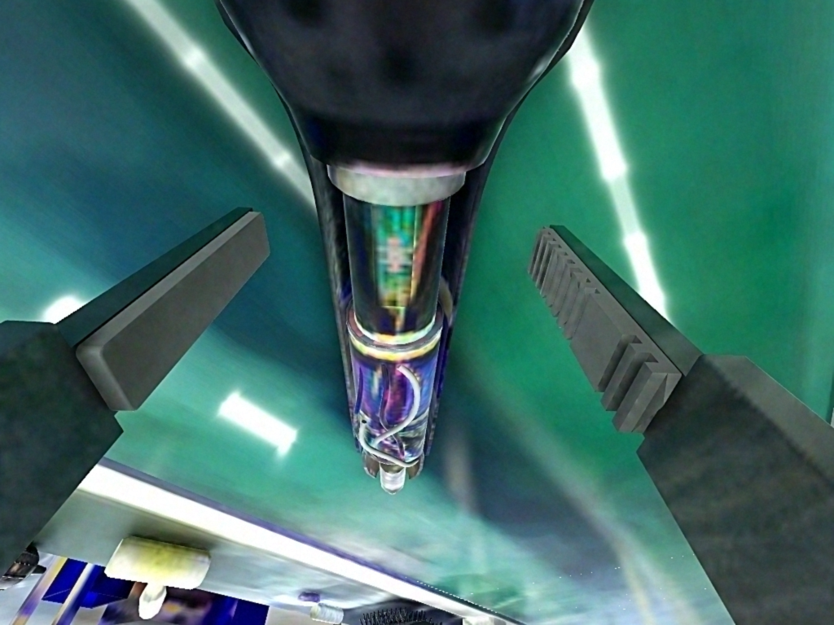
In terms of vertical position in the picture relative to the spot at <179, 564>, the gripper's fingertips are further up.
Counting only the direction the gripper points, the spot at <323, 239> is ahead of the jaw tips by 1.1 cm.
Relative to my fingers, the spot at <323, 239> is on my left.
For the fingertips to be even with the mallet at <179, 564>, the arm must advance 5.4 cm.
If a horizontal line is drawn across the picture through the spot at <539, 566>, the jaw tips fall above it.
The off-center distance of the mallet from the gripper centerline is 22.0 cm left.
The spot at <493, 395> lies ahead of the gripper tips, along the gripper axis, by 5.4 cm.
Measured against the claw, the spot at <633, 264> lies right.
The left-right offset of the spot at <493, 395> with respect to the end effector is 4.8 cm right.
